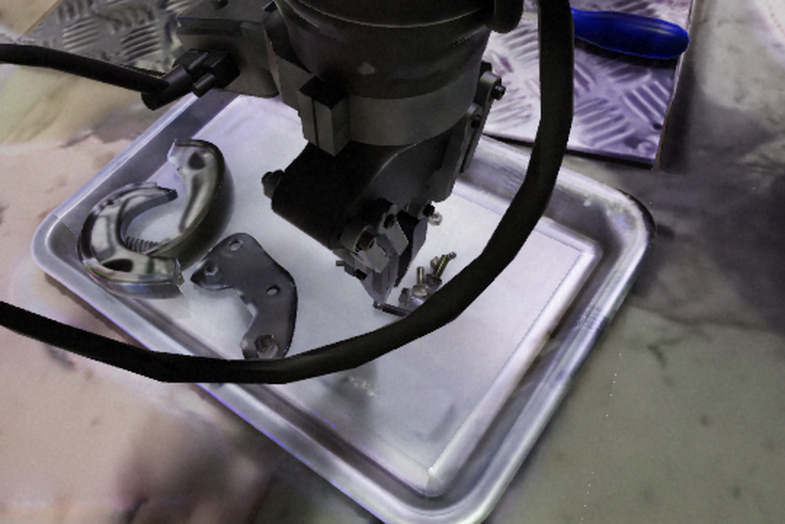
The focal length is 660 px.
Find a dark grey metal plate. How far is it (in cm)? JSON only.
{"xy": [221, 270], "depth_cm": 37.7}
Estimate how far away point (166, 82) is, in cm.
20.2
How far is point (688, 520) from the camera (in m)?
0.28
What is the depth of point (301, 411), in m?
0.33
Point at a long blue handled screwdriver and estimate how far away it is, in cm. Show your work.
Pixel: (649, 40)
Edges: (624, 53), (631, 13)
Span in the image = √((631 − 624)² + (53 − 13)²) = 41 px
Actual span ≈ 2.5 cm
Distance from the camera = focal length × actual span ÷ span in the image = 660 × 2.5 ÷ 41 = 40.2 cm
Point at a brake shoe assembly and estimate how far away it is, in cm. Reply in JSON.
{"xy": [98, 239], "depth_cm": 37.0}
